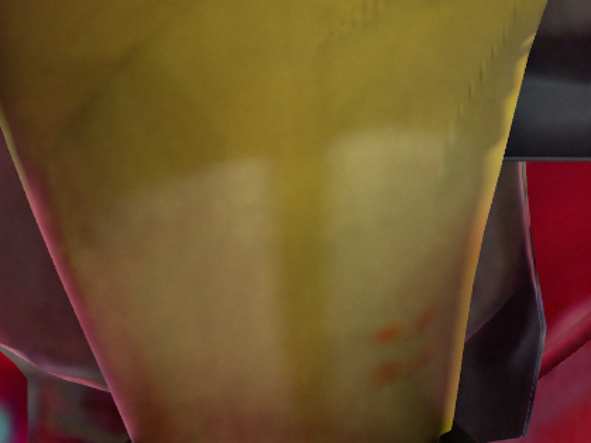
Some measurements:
[request] Camera distance of the surface at [334, 336]?
[reply] about 73 mm
[request] The surface at [264, 359] to the surface at [145, 58], how far?
[reply] about 30 mm
[request] Would the surface at [264, 359] be farther from the viewpoint than the surface at [471, 364]? Write 1 for yes and 0 for no.
[reply] 0
[request] When you look at this photo, can you tell me which of the two, the surface at [270, 373] or the surface at [145, 58], is positioned farther away from the camera that took it?
[reply] the surface at [270, 373]
[request] In three-dimensional space, how far apart are the surface at [270, 373] and the surface at [178, 313]?
[reply] about 13 mm
[request] Is distance camera to the surface at [171, 272] smaller than 40 mm? Write 1 for yes and 0 for no.
[reply] 0
[request] If I drew a straight line from the surface at [171, 272] to the surface at [334, 336], how long would it be?
[reply] about 18 mm
[request] Give the depth of the surface at [178, 313] relative to the camera.
[reply] about 65 mm
